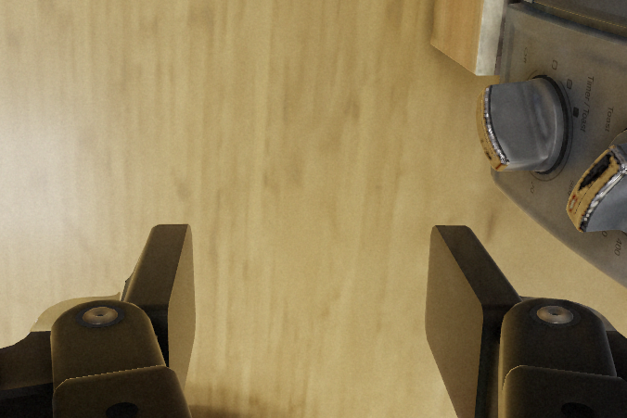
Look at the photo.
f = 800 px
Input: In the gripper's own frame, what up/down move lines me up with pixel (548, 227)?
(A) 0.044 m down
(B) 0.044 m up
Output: A
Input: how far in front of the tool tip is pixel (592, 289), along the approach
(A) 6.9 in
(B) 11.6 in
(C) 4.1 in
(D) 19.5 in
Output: B
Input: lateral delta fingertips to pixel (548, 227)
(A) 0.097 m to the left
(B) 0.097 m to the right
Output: B
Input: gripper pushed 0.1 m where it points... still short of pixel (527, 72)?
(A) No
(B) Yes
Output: B
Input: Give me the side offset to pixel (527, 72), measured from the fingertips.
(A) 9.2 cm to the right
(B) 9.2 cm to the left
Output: A
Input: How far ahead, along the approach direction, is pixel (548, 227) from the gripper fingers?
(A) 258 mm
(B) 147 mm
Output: B
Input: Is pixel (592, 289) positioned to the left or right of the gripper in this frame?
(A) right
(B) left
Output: A
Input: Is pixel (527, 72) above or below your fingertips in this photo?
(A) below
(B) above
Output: B
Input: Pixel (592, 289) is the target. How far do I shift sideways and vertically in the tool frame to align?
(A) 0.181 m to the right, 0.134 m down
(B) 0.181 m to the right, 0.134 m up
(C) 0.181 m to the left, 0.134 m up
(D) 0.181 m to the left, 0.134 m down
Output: A
